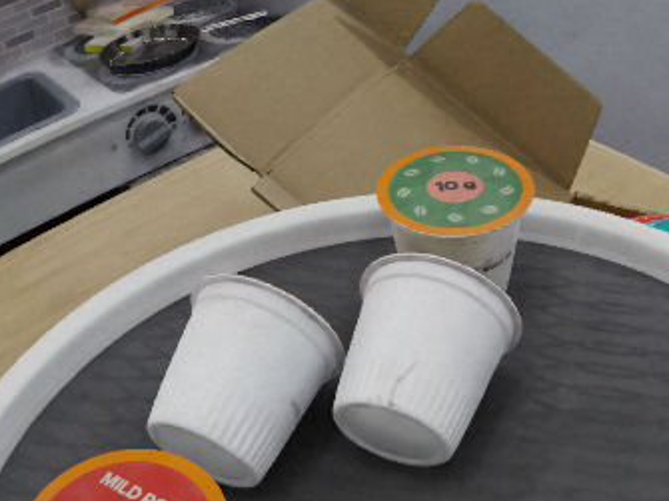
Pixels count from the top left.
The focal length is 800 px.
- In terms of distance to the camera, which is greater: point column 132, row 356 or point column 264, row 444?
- point column 132, row 356
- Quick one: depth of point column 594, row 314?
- 26.0 centimetres
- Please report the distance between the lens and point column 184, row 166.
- 73.0 centimetres
